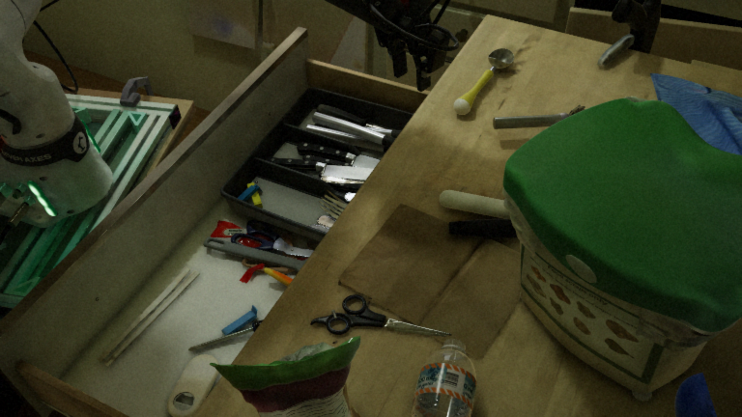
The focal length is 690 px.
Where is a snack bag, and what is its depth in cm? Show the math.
Position in the image: (317, 375)
Edges: (223, 376), (347, 376)
Size in the image = 347 - 223 = 124 px
Real size ≈ 11.0 cm
Depth = focal length · real size / size in the image = 690 · 11.0 / 124 = 61.2 cm
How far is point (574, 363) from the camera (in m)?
0.803
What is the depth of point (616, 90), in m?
1.140
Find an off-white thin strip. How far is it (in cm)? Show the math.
Position in the image: (112, 347)
Edges: (99, 361), (188, 268)
Size in the image = √((188 - 99)² + (361 - 268)²) = 129 px
Real size ≈ 20.0 cm
Depth = focal length · real size / size in the image = 690 · 20.0 / 129 = 107.0 cm
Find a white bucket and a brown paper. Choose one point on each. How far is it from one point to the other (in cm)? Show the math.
White bucket: at (628, 282), depth ≈ 62.6 cm
Brown paper: at (457, 288), depth ≈ 87.4 cm
Offset across the image ≈ 12.8 cm
Depth offset = 87.4 - 62.6 = 24.8 cm
Total distance = √(offset across the image² + depth offset²) = √(12.8² + 24.8²) = 27.9 cm
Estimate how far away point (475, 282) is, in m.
0.881
